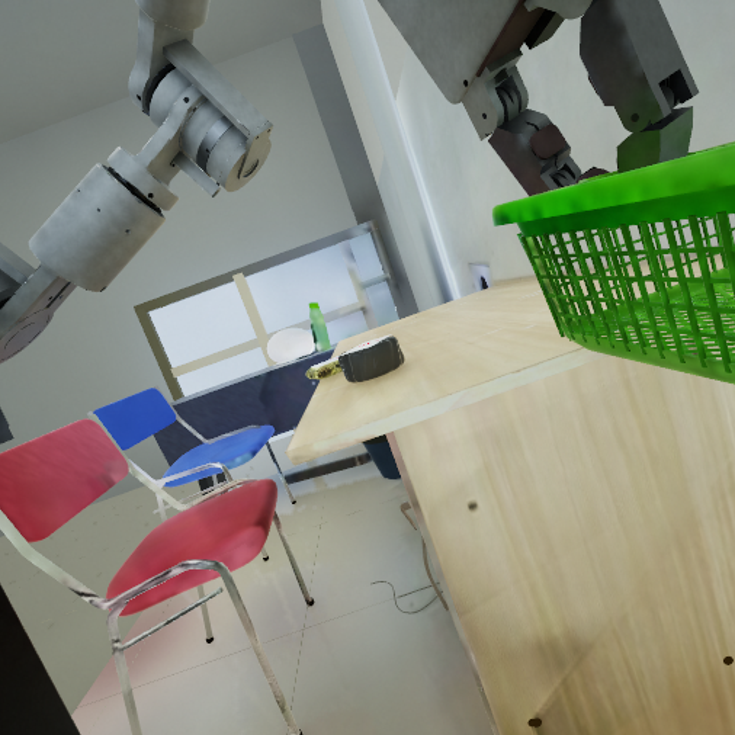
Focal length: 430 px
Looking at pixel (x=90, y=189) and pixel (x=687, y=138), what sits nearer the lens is pixel (x=687, y=138).
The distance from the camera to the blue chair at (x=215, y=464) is 163.6 cm.
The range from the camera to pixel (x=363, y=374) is 57.3 cm.
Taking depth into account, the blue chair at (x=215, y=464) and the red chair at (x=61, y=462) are 65.8 cm apart.
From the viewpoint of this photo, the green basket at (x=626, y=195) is 17.4 cm away.
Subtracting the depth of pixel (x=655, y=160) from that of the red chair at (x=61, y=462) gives 73.9 cm.
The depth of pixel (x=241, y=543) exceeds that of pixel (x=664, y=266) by 59.3 cm.
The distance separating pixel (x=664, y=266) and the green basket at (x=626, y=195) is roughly 18.1 cm.
